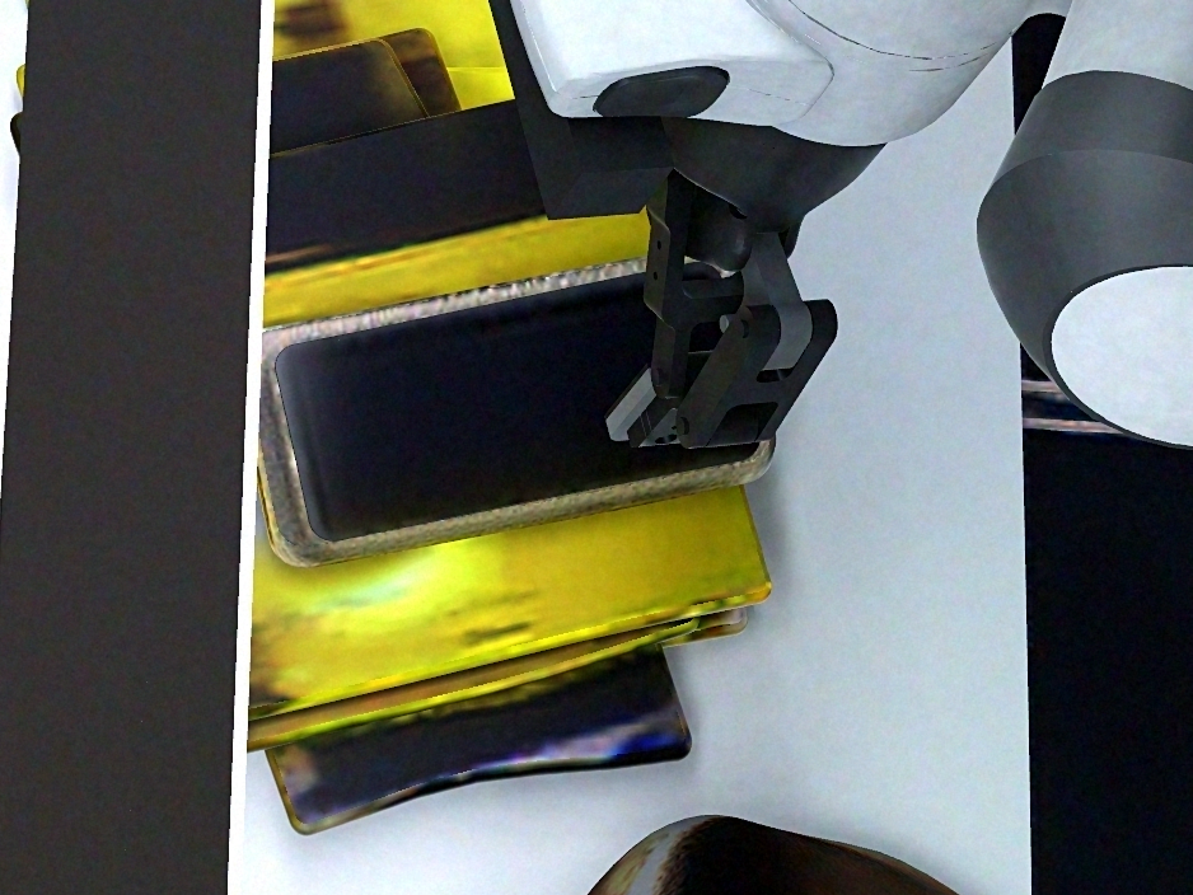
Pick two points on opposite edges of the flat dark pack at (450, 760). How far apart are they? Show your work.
Actual size ≈ 12.4 cm
Edge pixels: (283, 806), (678, 699)
Apparent size = √((678 − 283)² + (806 − 699)²) = 409 px
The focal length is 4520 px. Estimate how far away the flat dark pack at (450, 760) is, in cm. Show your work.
Distance from the camera = focal length × actual size ÷ apparent size = 4520 × 12.4 ÷ 409 = 137.0 cm
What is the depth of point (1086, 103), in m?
1.002
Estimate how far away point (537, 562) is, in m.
1.359
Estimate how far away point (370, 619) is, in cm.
135.0
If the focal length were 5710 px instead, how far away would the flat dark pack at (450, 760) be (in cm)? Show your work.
Distance from the camera = focal length × actual size ÷ apparent size = 5710 × 12.4 ÷ 409 = 173.1 cm
